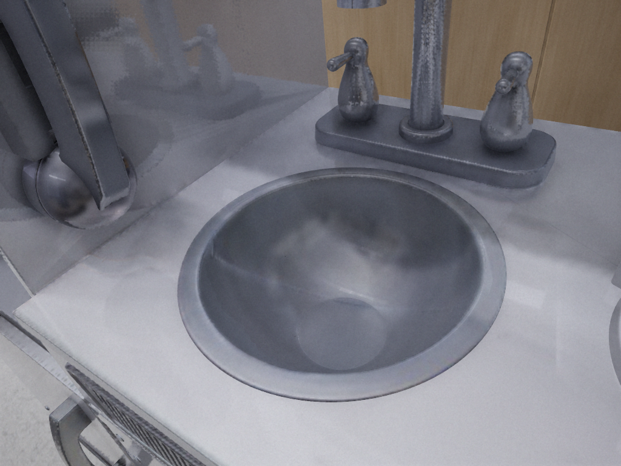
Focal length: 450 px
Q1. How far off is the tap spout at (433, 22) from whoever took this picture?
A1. 24.1 centimeters.

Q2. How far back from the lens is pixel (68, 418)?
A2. 30.5 centimeters.

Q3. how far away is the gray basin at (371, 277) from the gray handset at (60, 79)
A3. 19.6 centimeters.

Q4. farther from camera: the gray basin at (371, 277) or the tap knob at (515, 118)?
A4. The gray basin.

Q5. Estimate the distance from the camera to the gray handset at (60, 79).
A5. 16.3 centimeters.

